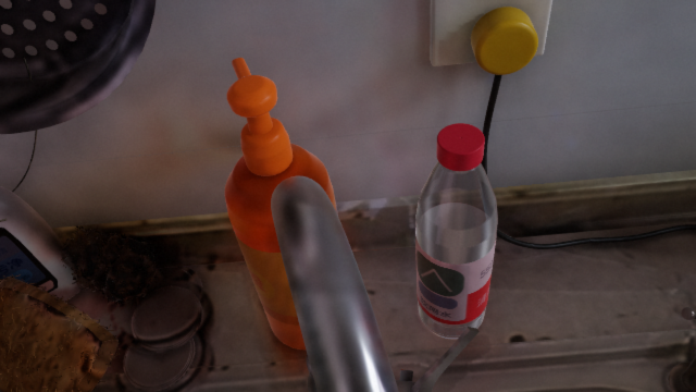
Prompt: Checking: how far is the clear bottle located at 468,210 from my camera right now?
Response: 15.6 inches

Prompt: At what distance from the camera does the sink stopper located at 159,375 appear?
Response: 20.3 inches

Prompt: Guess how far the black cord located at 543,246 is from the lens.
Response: 21.7 inches

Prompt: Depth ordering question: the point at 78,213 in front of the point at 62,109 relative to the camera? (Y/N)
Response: N

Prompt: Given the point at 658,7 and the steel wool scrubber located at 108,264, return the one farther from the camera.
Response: the steel wool scrubber located at 108,264

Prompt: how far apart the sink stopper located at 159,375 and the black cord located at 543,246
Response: 14.7 inches

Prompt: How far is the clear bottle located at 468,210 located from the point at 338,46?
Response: 6.4 inches

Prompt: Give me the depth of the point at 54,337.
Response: 19.6 inches

